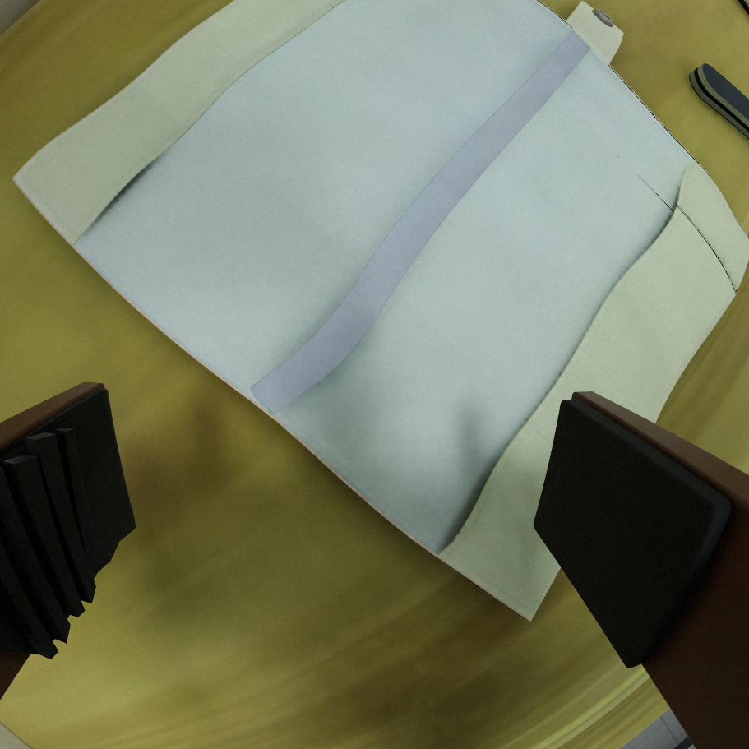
| the white cloth wrap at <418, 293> lateral side vs the fingertips | right |
| pixel <180, 676> or pixel <154, 245> closer to end-of-arm tool | pixel <154, 245> |
| side offset from the gripper to pixel <730, 189> (centimeters) | 20 to the right |
| forward gap from the gripper tips along the approach axis to the white cloth wrap (centimeters) | 7 |
| Vertical direction from the tool axis to the white cloth wrap in wrist view | up |
